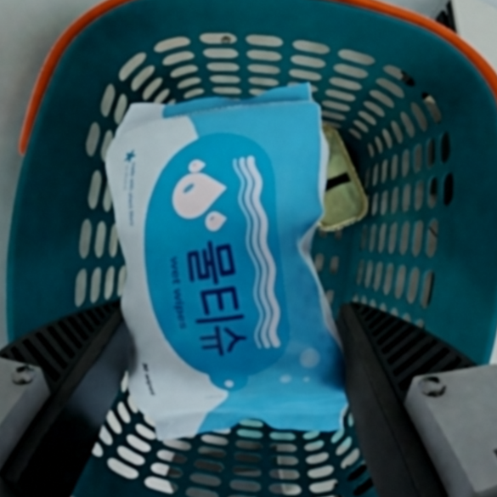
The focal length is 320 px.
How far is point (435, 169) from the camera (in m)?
0.194
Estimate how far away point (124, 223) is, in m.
0.098
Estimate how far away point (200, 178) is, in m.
0.092
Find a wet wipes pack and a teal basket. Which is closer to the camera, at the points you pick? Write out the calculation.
Wet wipes pack: pixel (192, 196), depth: about 9.1 cm
Teal basket: pixel (31, 302), depth: about 14.2 cm
Depths: 9.1 < 14.2
Answer: wet wipes pack
